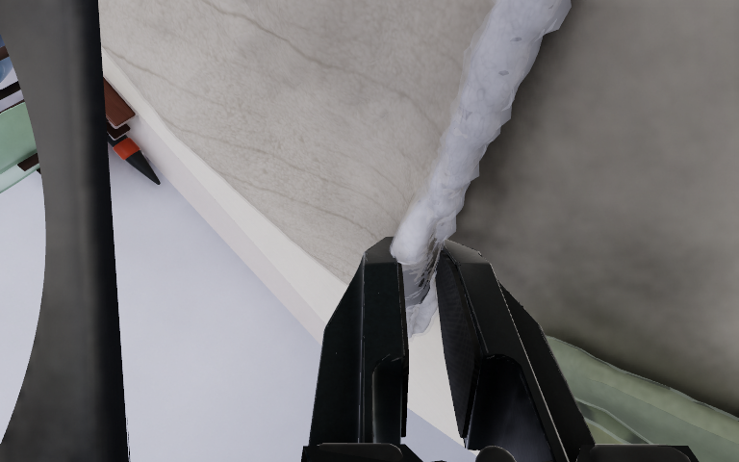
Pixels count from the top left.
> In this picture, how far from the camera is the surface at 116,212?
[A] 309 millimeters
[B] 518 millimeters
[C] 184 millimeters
B
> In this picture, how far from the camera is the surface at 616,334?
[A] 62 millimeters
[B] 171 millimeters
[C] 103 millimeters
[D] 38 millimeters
C
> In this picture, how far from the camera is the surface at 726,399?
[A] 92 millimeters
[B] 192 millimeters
A
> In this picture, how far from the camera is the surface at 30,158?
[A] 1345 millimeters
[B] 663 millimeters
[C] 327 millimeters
C
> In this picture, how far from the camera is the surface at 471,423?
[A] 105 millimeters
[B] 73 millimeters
B
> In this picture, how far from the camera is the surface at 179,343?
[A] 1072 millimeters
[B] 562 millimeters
B
